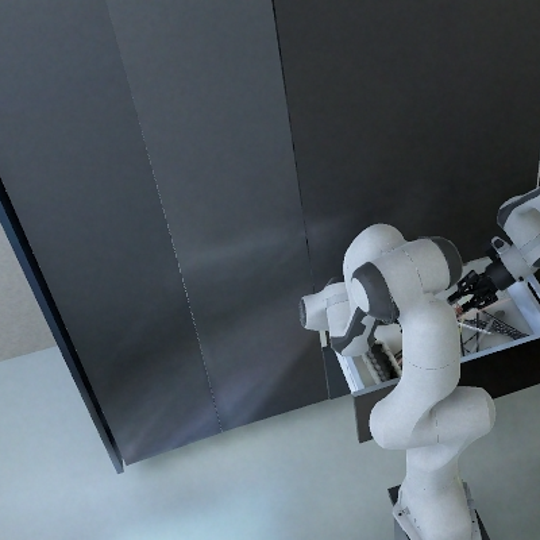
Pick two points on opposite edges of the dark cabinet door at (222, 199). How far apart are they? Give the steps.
Real size ~ 29.4 cm
Endpoints: (165, 215), (296, 180)
Size in the image = sqrt((296 - 165)**2 + (215 - 180)**2) = 136 px
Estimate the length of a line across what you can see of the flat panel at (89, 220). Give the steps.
Real size ~ 28.1 cm
Endpoints: (27, 238), (161, 201)
Size in the image = sqrt((161 - 27)**2 + (238 - 201)**2) = 139 px
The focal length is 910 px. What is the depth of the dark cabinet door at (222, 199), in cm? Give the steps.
Depth = focal length * real size / size in the image = 910 * 29.4 / 136 = 196.7 cm
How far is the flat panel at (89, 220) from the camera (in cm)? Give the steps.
Depth = focal length * real size / size in the image = 910 * 28.1 / 139 = 184.0 cm
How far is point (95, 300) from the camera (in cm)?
205.0
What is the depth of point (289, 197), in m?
2.044
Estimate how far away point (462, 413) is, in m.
1.801
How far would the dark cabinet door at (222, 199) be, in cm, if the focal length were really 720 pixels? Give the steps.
Depth = focal length * real size / size in the image = 720 * 29.4 / 136 = 155.6 cm
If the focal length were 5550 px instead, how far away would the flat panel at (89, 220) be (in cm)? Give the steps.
Depth = focal length * real size / size in the image = 5550 * 28.1 / 139 = 1122.0 cm
